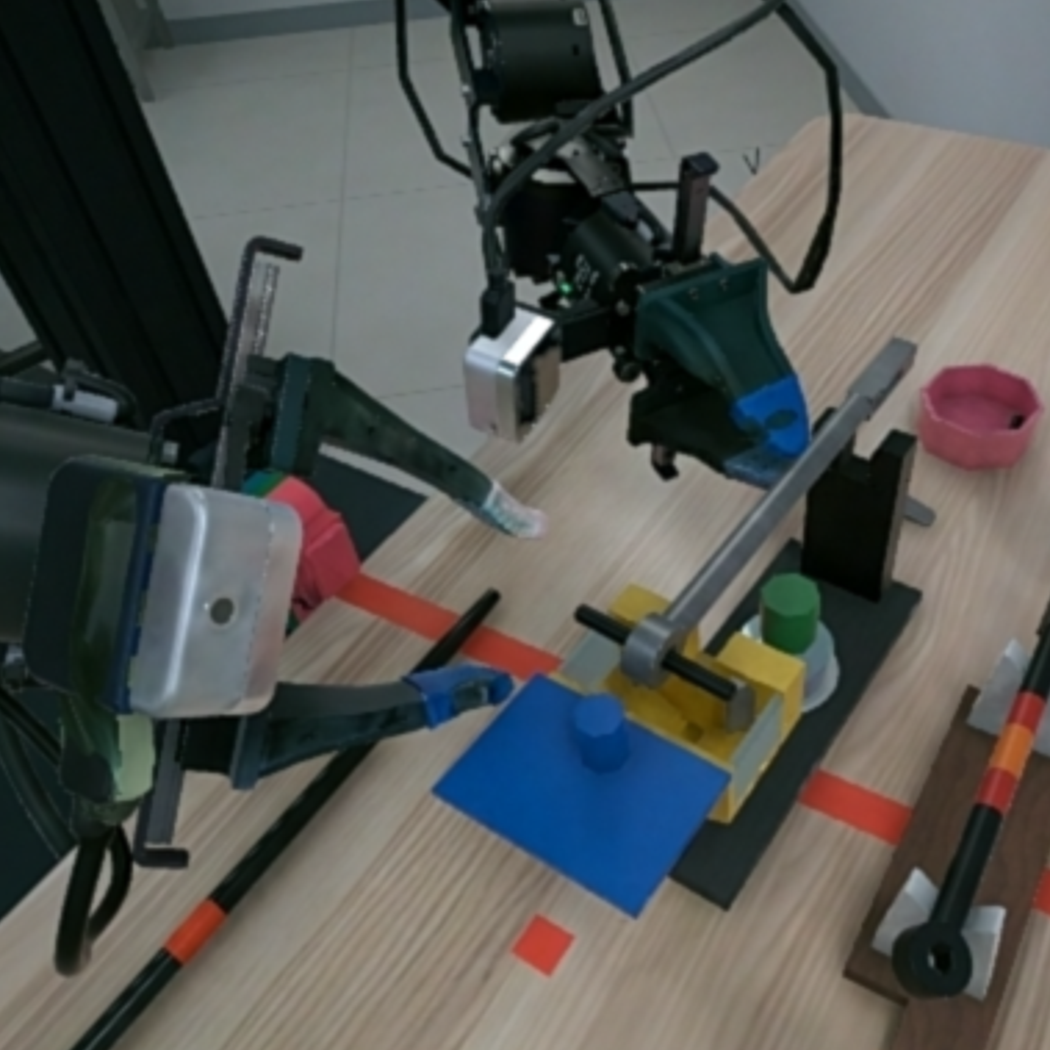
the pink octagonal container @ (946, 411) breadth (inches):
3
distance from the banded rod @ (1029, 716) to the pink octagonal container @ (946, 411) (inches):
11
